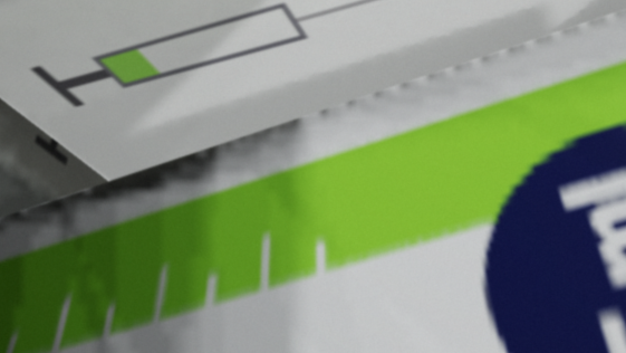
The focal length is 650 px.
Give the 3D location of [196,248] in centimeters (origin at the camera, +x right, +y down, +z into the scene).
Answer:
(-1.9, 1.2, 11.8)

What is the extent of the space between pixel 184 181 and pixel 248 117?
47 mm

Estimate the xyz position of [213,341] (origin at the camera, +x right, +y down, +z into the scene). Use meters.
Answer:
(-0.014, 0.025, 0.106)

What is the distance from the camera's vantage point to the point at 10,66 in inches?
6.49

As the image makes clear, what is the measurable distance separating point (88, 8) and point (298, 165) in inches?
2.48

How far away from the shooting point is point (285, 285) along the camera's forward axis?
0.345 feet

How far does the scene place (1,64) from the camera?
0.540 ft

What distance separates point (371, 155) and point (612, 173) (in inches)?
1.59

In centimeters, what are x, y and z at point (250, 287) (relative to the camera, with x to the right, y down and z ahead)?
(-0.9, 1.7, 10.8)

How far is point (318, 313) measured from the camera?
99 millimetres

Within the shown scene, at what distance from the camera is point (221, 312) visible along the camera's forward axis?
10.8 centimetres

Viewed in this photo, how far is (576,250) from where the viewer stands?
84 mm

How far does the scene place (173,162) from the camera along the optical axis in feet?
0.438

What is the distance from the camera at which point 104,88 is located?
0.168 m

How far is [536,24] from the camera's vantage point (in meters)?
0.135

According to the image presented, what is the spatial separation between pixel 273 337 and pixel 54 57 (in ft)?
0.311

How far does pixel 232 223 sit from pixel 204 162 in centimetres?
1.7

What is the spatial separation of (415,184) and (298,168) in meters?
0.024
